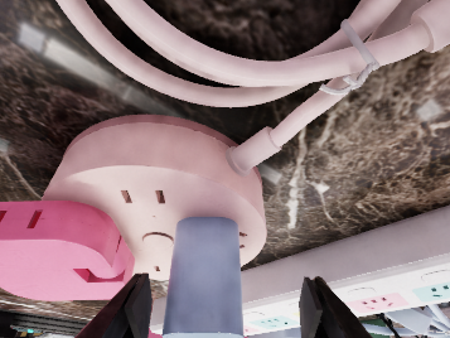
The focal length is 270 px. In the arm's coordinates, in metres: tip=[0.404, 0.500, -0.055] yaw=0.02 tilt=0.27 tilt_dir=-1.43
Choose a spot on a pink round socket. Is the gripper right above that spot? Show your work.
Pink round socket: pixel (204, 180)
Spot straight below the gripper: (224, 225)
Gap right in the image ≈ -0.007 m
Gap up in the image ≈ 0.029 m
Image right, in the arm's axes = (cos(yaw), sin(yaw)) = (cos(0.02), sin(0.02)) = (1.000, 0.020)
Image up, in the arm's axes = (-sin(yaw), cos(yaw)) = (-0.020, 1.000)
Move = gap right * image right + gap up * image up = -0.007 * (1.000, 0.020) + 0.029 * (-0.020, 1.000) = (-0.008, 0.029) m
New position = tip + move = (0.404, 0.500) + (-0.008, 0.029) = (0.396, 0.529) m
Distance to move = sqrt((-0.008)^2 + 0.029^2) = 0.030 m
Lined up (within 0.02 m)? 0.030 >= 0.02, so no
